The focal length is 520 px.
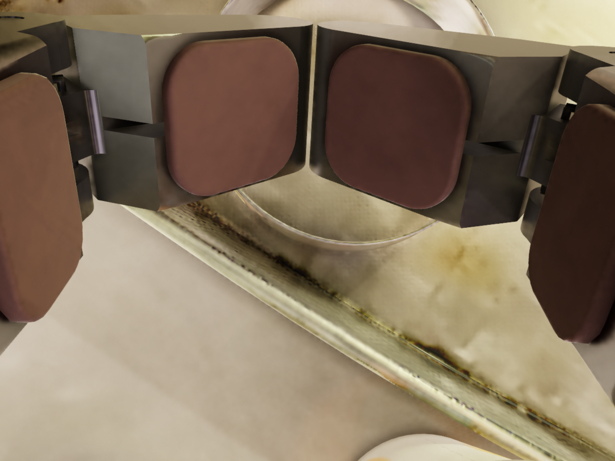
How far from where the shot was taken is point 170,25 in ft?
0.327

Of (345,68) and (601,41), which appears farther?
(601,41)

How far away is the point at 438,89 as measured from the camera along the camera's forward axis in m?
0.093

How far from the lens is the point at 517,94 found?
0.092 meters

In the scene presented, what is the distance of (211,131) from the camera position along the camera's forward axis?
100 mm

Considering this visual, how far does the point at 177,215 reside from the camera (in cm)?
20.3

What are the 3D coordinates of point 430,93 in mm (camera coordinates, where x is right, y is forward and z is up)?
(22, 95, 25)

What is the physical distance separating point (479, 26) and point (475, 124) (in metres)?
0.143

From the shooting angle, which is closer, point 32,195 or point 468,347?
point 32,195

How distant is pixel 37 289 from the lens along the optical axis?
67 millimetres

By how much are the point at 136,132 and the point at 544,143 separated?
0.249 feet

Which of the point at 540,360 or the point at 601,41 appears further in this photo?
the point at 601,41

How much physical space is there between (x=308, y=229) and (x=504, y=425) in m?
0.108

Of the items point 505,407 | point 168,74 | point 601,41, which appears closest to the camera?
point 168,74

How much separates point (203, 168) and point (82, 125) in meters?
0.023

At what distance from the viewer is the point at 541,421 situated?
0.216 m

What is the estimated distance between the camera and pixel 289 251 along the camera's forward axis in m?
0.223

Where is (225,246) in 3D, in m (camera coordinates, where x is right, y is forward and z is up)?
(-0.032, 0.204, -0.006)

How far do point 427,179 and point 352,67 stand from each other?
0.089ft

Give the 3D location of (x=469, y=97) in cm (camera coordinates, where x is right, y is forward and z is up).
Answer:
(2.9, 9.2, 2.4)

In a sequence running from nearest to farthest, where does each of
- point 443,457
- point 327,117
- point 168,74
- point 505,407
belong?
point 168,74, point 327,117, point 443,457, point 505,407

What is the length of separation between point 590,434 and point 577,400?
0.58 inches

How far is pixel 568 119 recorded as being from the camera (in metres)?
0.094
